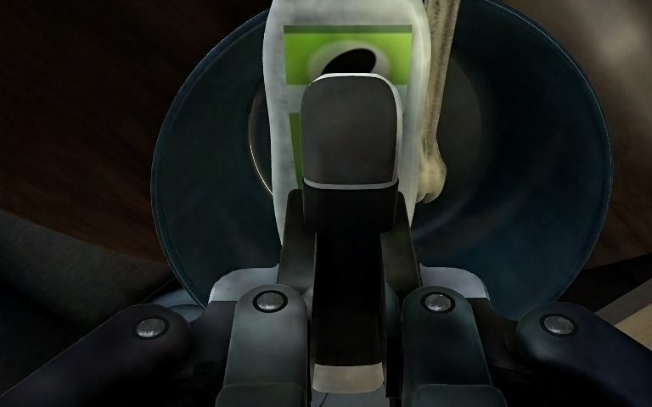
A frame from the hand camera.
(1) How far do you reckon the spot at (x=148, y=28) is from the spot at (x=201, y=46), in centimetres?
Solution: 2.4 cm
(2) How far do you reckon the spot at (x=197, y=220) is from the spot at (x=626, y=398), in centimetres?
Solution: 21.1 cm
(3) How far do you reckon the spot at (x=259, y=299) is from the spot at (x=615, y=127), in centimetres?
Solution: 25.6 cm
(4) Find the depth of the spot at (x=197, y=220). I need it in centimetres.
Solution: 27.7 cm
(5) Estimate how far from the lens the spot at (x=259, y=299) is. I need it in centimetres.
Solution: 10.7 cm
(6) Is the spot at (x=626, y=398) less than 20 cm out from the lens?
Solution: Yes
